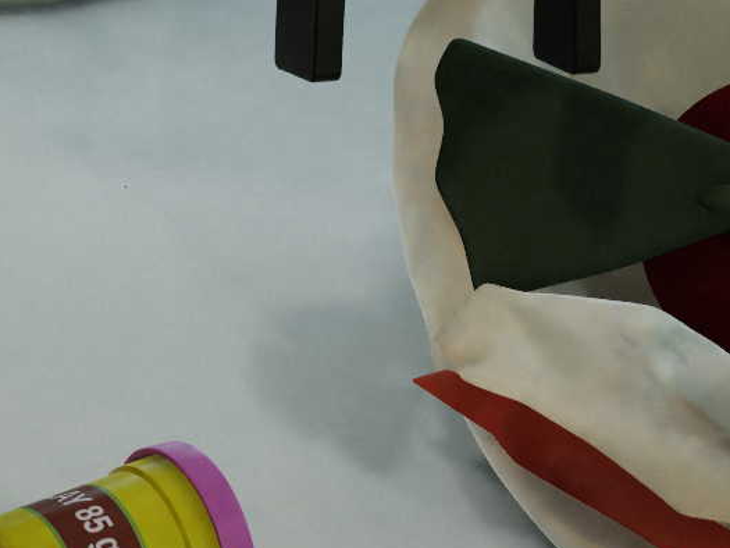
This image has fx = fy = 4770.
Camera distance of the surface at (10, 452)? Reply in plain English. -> In camera coordinates, the surface at (10, 452) has a depth of 1.19 m.
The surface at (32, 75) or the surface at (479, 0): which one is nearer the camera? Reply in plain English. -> Of the two, the surface at (32, 75) and the surface at (479, 0), the one nearest the camera is the surface at (479, 0).
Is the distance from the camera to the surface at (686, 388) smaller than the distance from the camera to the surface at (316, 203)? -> Yes.
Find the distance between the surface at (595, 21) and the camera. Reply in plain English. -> From where the picture was taken, the surface at (595, 21) is about 1.07 m away.
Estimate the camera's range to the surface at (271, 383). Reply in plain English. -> From the viewpoint of this photo, the surface at (271, 383) is 1.20 m away.
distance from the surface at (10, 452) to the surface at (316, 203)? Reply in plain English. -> The distance separating the surface at (10, 452) and the surface at (316, 203) is roughly 0.14 m.
